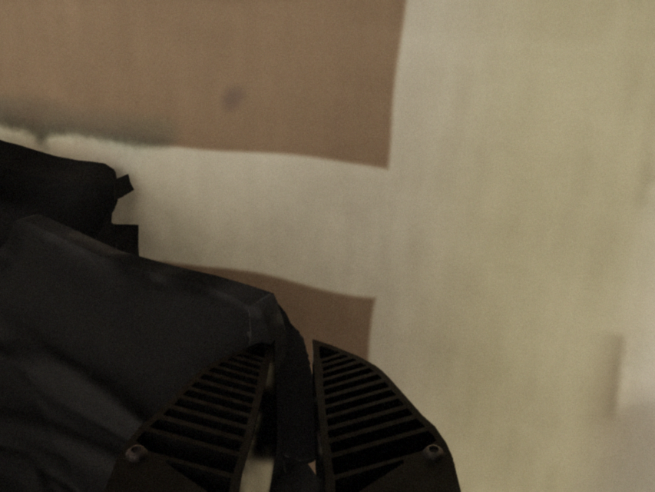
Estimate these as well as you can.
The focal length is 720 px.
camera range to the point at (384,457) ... 5 inches.
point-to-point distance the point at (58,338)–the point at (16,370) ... 1 inch.
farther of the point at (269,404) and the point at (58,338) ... The point at (58,338).
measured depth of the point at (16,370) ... 8 inches.
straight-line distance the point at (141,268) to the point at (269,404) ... 2 inches.
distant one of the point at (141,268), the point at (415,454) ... The point at (141,268).
